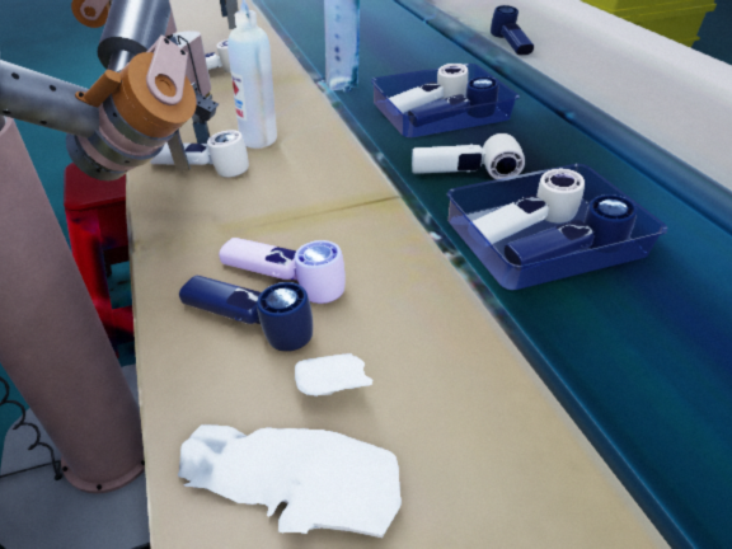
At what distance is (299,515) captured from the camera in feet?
1.347

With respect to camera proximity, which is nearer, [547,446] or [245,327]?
[547,446]

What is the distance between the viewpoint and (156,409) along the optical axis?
51.1 centimetres

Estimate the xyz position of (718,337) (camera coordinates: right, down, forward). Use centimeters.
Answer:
(37.8, 6.8, 61.7)

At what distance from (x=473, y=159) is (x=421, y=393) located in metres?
0.423

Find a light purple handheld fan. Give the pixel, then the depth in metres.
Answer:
(322,272), 0.589 metres

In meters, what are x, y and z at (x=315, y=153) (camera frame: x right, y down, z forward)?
(-0.084, -0.200, 0.885)

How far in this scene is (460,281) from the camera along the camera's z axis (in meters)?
0.663

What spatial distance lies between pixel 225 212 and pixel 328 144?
244mm

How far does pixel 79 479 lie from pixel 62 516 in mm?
77

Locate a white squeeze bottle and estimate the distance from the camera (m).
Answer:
[250, 65], 0.796 m

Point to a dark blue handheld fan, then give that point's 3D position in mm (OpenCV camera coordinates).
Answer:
[201, 292], at (-185, 21, 591)

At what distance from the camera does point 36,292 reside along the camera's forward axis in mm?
775

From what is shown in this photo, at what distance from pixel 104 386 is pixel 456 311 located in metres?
0.711

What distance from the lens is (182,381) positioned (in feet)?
1.759

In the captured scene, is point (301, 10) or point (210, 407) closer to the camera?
point (210, 407)

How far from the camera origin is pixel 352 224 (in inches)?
29.23

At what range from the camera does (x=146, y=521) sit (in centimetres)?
107.5

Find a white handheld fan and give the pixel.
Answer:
[217, 145]

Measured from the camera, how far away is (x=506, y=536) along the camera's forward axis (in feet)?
1.445
